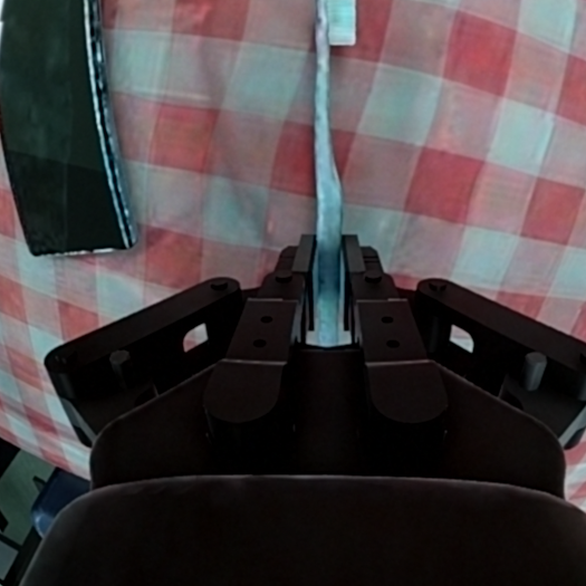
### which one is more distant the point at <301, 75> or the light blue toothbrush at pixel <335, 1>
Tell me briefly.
It's the point at <301, 75>.

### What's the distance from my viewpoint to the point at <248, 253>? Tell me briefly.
I'd say 18.8 cm.

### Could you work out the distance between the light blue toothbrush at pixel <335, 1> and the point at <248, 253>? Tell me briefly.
Somewhere around 11.8 cm.

